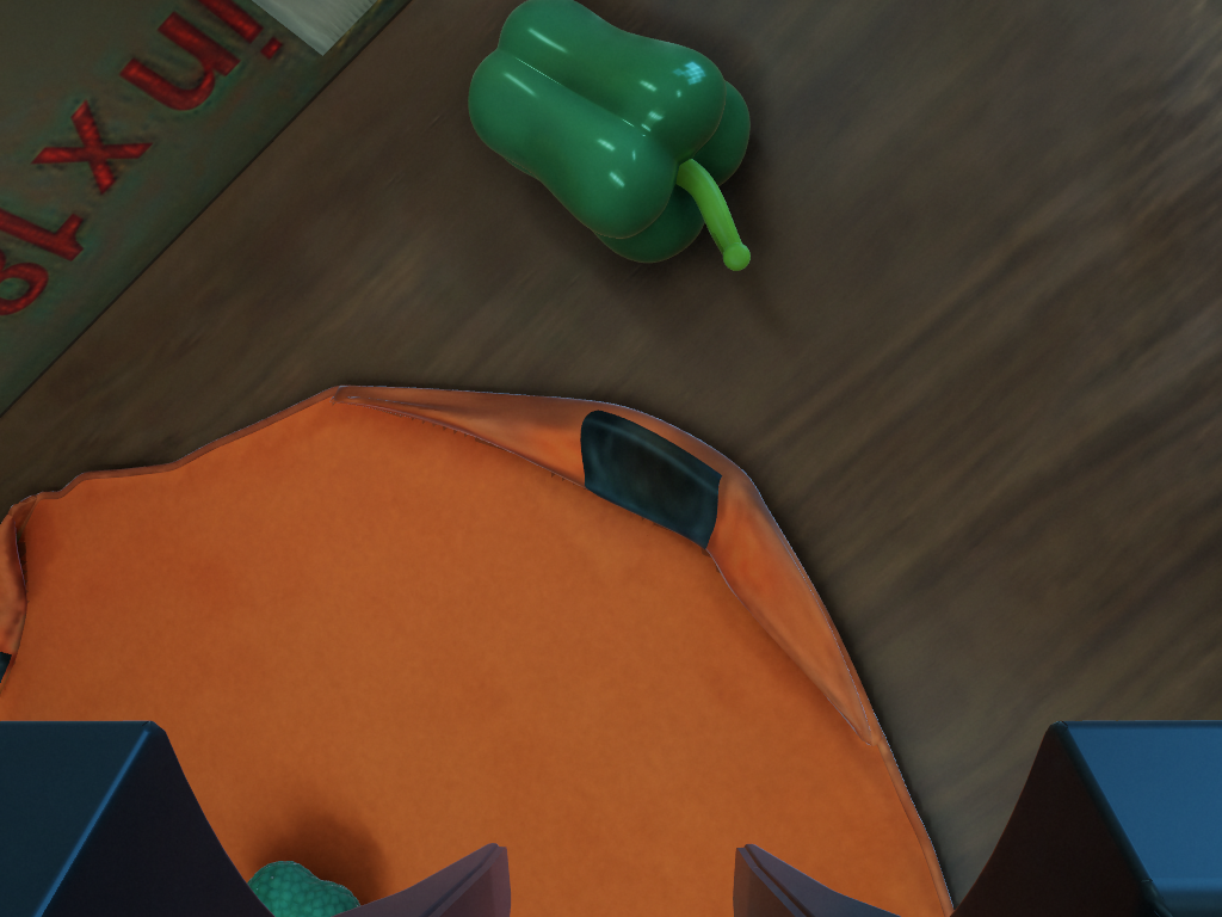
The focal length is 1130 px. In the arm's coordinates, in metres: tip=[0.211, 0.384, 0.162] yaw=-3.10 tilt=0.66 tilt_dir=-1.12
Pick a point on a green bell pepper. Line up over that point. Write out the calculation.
Green bell pepper: pixel (640, 142)
Where the gripper would land: (762, 736)
Offset right in the image ≈ -0.017 m
Offset up in the image ≈ 0.126 m
Image right, in the arm's axes = (cos(yaw), sin(yaw)) = (cos(-3.10), sin(-3.10)) = (-0.999, -0.042)
Image up, in the arm's axes = (-sin(yaw), cos(yaw)) = (0.042, -0.999)
Move = offset right × image right + offset up × image up = -0.017 × (-0.999, -0.042) + 0.126 × (0.042, -0.999) = (0.022, -0.125) m
Target = tip + move = (0.211, 0.384) + (0.022, -0.125) = (0.233, 0.259) m
Length of the move = √(0.022² + (-0.125)²) = 0.127 m
Lined up to begin with (within 0.02 m)? 0.127 ≥ 0.02, so no
